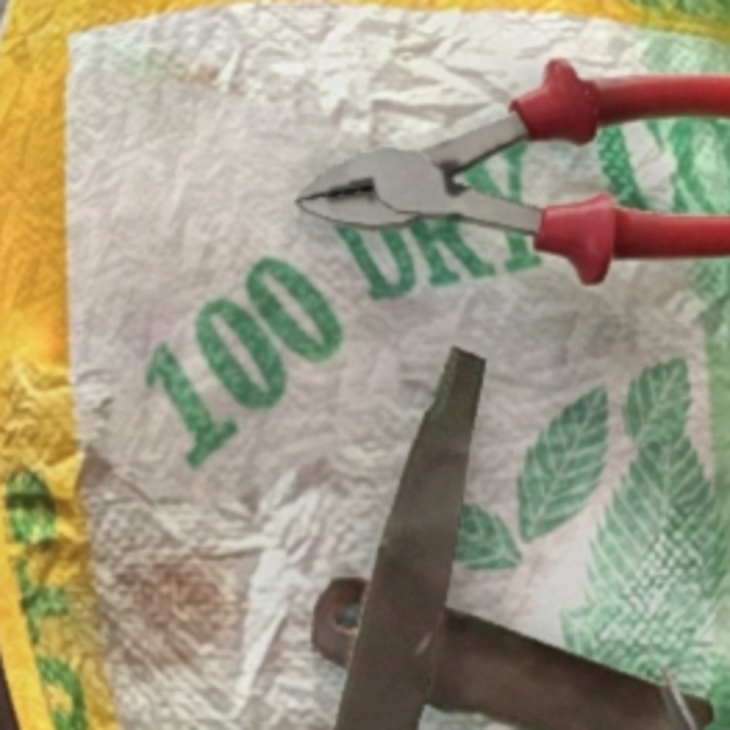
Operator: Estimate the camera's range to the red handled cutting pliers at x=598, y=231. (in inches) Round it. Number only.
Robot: 7
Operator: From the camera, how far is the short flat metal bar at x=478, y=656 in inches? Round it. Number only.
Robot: 7
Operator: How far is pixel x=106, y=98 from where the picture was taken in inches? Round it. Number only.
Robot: 8
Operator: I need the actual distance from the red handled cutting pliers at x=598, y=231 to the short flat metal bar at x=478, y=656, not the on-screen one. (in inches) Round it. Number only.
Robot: 5
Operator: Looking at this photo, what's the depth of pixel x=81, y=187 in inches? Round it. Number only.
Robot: 8
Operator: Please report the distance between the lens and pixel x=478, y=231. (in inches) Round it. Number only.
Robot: 8
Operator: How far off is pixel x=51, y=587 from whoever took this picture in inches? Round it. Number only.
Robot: 7
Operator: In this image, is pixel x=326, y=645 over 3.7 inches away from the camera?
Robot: Yes
